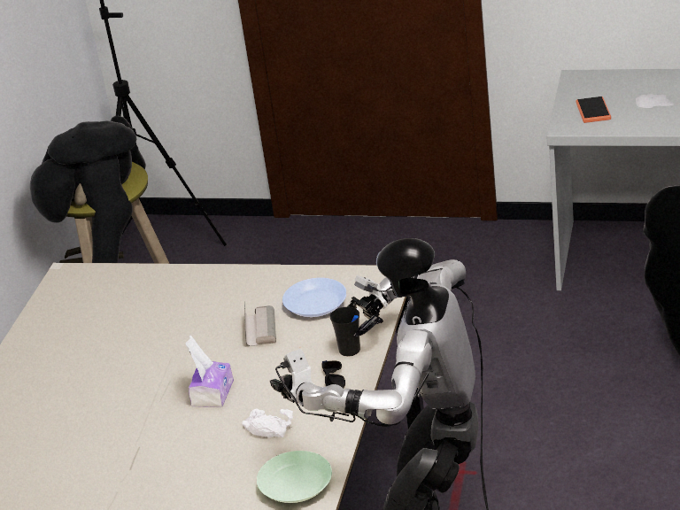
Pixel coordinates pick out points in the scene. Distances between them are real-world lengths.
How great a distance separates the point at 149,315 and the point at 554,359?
158.8 cm

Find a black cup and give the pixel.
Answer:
(351, 347)

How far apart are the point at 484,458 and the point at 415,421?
82.1 cm

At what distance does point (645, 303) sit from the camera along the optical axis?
5566 millimetres

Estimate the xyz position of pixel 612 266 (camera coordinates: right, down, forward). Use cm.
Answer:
(103.7, 4.2, 579.5)

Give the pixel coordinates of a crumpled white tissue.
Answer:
[266,422]

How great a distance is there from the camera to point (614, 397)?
5130 millimetres

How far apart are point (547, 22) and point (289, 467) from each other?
8.166 feet

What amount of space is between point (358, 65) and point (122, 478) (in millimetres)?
2523

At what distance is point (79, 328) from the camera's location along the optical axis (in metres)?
4.466

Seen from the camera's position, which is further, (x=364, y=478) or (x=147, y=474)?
(x=364, y=478)

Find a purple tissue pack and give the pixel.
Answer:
(203,385)

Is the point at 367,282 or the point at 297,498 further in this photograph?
the point at 367,282

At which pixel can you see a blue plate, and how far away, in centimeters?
(304, 300), 444.0 centimeters

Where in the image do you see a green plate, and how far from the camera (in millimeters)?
[281, 480], 3780 millimeters

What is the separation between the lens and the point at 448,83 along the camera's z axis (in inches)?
231.77

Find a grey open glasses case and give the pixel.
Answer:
(269, 320)

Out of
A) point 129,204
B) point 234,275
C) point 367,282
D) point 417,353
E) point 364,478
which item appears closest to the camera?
point 417,353

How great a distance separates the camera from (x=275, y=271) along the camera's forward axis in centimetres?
459.8

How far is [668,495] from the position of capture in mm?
4701

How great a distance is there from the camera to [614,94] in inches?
217.69

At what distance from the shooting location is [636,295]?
5615 millimetres

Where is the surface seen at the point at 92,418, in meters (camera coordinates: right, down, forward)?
(-0.666, 0.439, 4.091)
